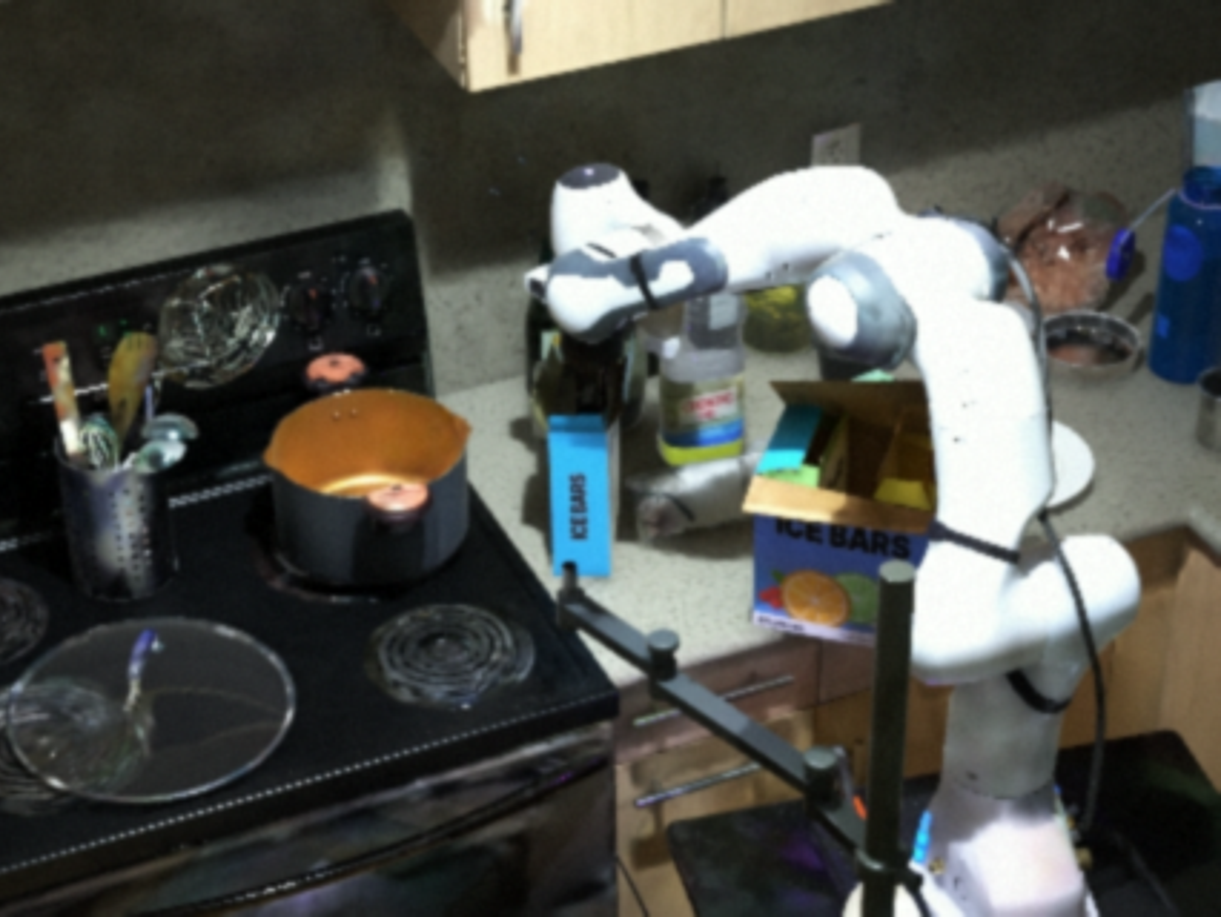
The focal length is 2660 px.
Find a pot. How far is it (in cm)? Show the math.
Position in the image: (348, 477)
Edges: (272, 436), (466, 529)
Apparent size = √((466 − 272)² + (529 − 436)²) = 215 px
Physical size ≈ 25.0 cm
Distance = focal length × physical size / apparent size = 2660 × 25.0 / 215 = 309.3 cm
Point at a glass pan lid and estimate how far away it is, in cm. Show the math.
Position in the image: (170, 743)
Edges: (5, 710), (295, 710)
Apparent size = 295 − 5 = 290 px
Physical size ≈ 30.8 cm
Distance = focal length × physical size / apparent size = 2660 × 30.8 / 290 = 282.5 cm
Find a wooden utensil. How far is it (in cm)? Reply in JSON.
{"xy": [133, 362], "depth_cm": 297.4}
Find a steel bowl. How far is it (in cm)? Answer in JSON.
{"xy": [1073, 333], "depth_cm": 351.4}
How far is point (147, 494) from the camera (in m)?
2.958
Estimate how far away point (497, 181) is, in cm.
329.9
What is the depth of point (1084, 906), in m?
2.684
